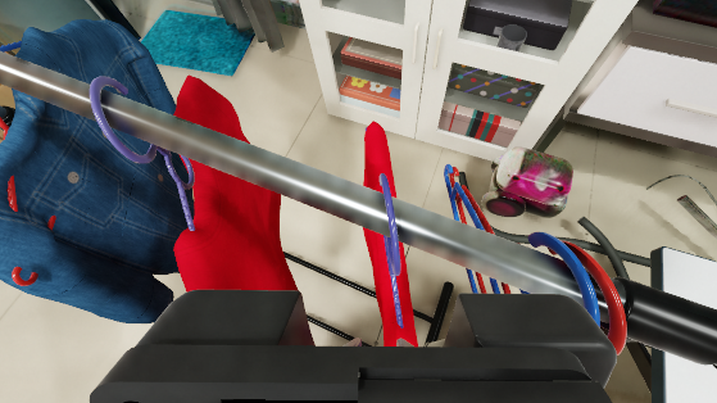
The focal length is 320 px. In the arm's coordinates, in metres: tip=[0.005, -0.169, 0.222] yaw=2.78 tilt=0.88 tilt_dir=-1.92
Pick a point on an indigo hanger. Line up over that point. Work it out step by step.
Indigo hanger: at (395, 259)
Going straight down, the gripper lands at: (384, 347)
Offset right in the image ≈ 0.008 m
Offset up in the image ≈ 0.043 m
Image right, in the arm's axes = (cos(yaw), sin(yaw)) = (cos(2.78), sin(2.78)) = (-0.935, 0.354)
Image up, in the arm's axes = (-sin(yaw), cos(yaw)) = (-0.354, -0.935)
Move = offset right × image right + offset up × image up = 0.008 × (-0.935, 0.354) + 0.043 × (-0.354, -0.935) = (-0.023, -0.037) m
New position = tip + move = (0.005, -0.169) + (-0.023, -0.037) = (-0.018, -0.206) m
Distance to move = √((-0.023)² + (-0.037)²) = 0.044 m
Lined up to begin with (within 0.02 m)? 0.044 ≥ 0.02, so no
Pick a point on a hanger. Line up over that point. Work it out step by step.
Hanger: at (580, 276)
Going straight down, the gripper lands at: (384, 347)
Offset right in the image ≈ 0.098 m
Offset up in the image ≈ 0.030 m
Image right, in the arm's axes = (cos(yaw), sin(yaw)) = (cos(2.78), sin(2.78)) = (-0.935, 0.354)
Image up, in the arm's axes = (-sin(yaw), cos(yaw)) = (-0.354, -0.935)
Move = offset right × image right + offset up × image up = 0.098 × (-0.935, 0.354) + 0.030 × (-0.354, -0.935) = (-0.102, 0.007) m
New position = tip + move = (0.005, -0.169) + (-0.102, 0.007) = (-0.097, -0.162) m
Distance to move = √((-0.102)² + 0.007²) = 0.102 m
Lined up to begin with (within 0.02 m)? 0.102 ≥ 0.02, so no
